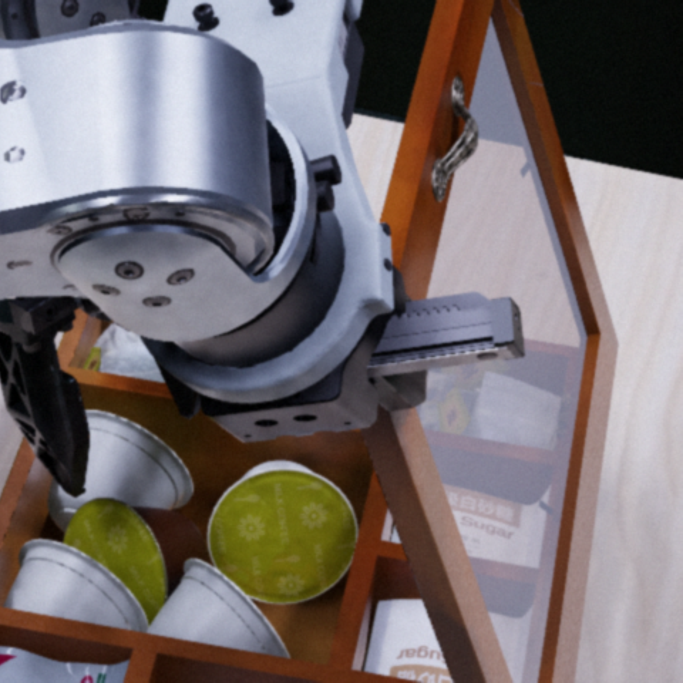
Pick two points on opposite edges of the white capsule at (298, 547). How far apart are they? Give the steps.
True size ≈ 5.3 cm
Edges: (231, 486), (337, 582)
Size in the image = √((337 − 231)² + (582 − 486)²) = 143 px
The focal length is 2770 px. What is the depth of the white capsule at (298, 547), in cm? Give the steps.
Depth = focal length × true size ÷ size in the image = 2770 × 5.3 ÷ 143 = 102.7 cm
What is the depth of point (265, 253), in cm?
59.8
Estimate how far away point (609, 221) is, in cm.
119.4
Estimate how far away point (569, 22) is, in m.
2.045
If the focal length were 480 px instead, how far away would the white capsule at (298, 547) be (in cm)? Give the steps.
Depth = focal length × true size ÷ size in the image = 480 × 5.3 ÷ 143 = 17.8 cm
